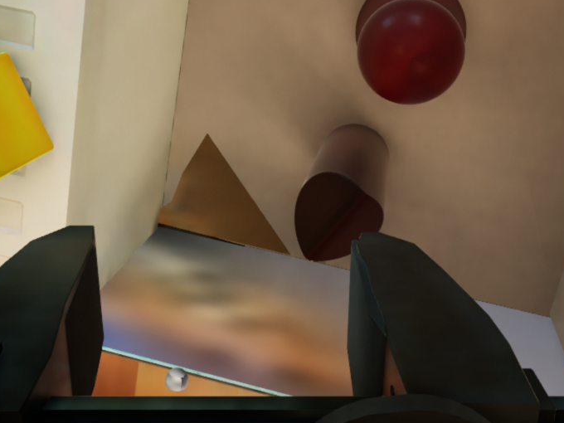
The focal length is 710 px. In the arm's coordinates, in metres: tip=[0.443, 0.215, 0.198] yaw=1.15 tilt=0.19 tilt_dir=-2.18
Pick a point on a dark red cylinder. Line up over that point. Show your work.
Dark red cylinder: pixel (338, 216)
Going straight down, the gripper lands at: (320, 119)
Error right in the picture ≈ 0.015 m
Error up in the picture ≈ -0.011 m
Picture right, in the arm's axes = (cos(yaw), sin(yaw)) = (cos(1.15), sin(1.15)) = (0.408, 0.913)
Picture up, in the arm's axes = (-sin(yaw), cos(yaw)) = (-0.913, 0.408)
Move = error right × picture right + error up × picture up = 0.015 × (0.408, 0.913) + (-0.011) × (-0.913, 0.408) = (0.016, 0.009) m
Target = tip + move = (0.443, 0.215) + (0.016, 0.009) = (0.459, 0.224) m
Distance to move = √(0.016² + 0.009²) = 0.018 m
Lined up before moving (within 0.02 m)? 0.018 < 0.02, so yes
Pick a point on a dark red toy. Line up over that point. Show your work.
Dark red toy: pixel (419, 62)
Going straight down, the gripper lands at: (320, 119)
Error right in the picture ≈ 0.035 m
Error up in the picture ≈ 0.033 m
Picture right, in the arm's axes = (cos(yaw), sin(yaw)) = (cos(1.15), sin(1.15)) = (0.408, 0.913)
Picture up, in the arm's axes = (-sin(yaw), cos(yaw)) = (-0.913, 0.408)
Move = error right × picture right + error up × picture up = 0.035 × (0.408, 0.913) + 0.033 × (-0.913, 0.408) = (-0.016, 0.045) m
Target = tip + move = (0.443, 0.215) + (-0.016, 0.045) = (0.427, 0.260) m
Distance to move = √((-0.016)² + 0.045²) = 0.048 m
Lined up before moving (within 0.02 m)? 0.048 ≥ 0.02, so no
